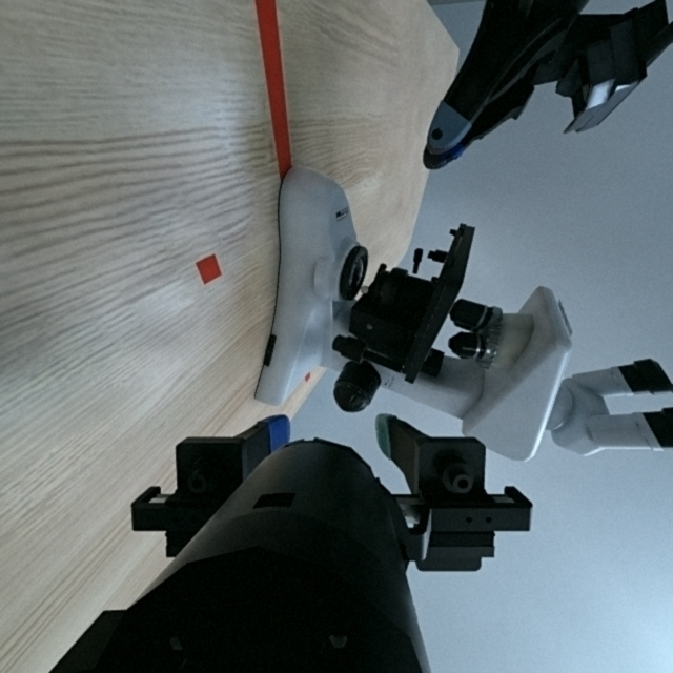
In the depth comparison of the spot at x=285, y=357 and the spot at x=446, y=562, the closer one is the spot at x=446, y=562.
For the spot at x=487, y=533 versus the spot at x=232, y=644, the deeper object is the spot at x=487, y=533.
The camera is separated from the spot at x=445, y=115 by eighteen centimetres.
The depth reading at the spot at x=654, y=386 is twenty-one centimetres.
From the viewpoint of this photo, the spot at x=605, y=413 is twenty-two centimetres away.
